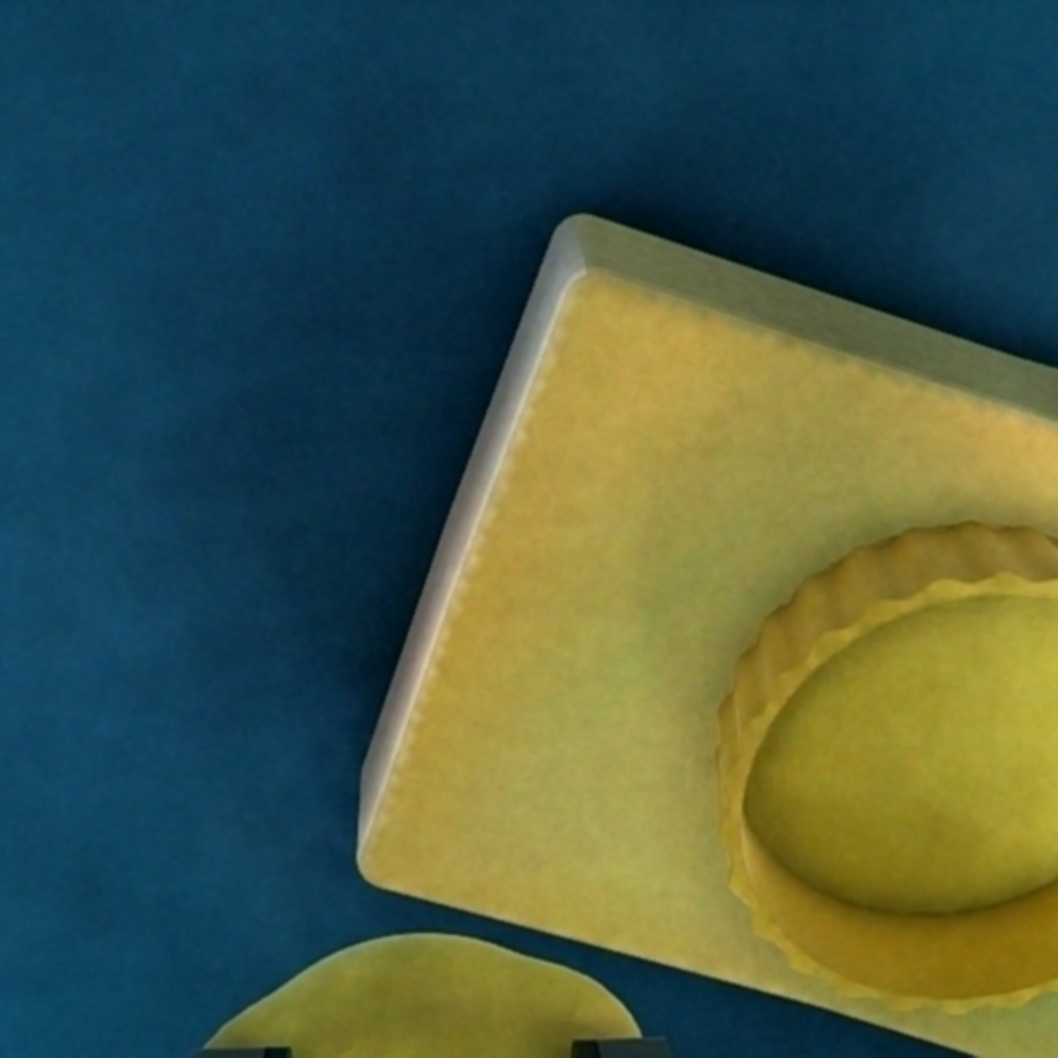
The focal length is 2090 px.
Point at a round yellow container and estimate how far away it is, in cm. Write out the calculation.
Position in the image: (934, 720)
Opposite edges: (948, 525), (1004, 1006)
Span in the image = √((1004 - 948)² + (1006 - 525)²) = 484 px
True span ≈ 4.7 cm
Distance from the camera = focal length · true span / span in the image = 2090 · 4.7 / 484 = 20.3 cm
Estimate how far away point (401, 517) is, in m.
0.220
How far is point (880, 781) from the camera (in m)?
0.202
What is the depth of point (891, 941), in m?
0.204
